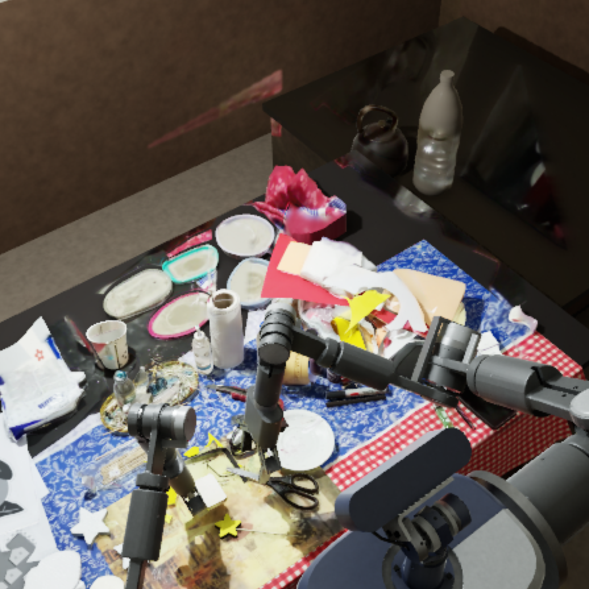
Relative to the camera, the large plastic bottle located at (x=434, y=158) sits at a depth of eight feet.
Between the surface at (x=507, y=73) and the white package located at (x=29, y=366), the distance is seven feet.
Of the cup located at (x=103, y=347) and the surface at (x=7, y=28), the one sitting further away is the surface at (x=7, y=28).
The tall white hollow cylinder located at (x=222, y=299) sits six feet from the camera.
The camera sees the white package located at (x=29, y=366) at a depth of six feet.
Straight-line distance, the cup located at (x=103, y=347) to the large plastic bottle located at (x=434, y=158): four feet.
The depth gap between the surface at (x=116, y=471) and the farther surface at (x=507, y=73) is four feet.
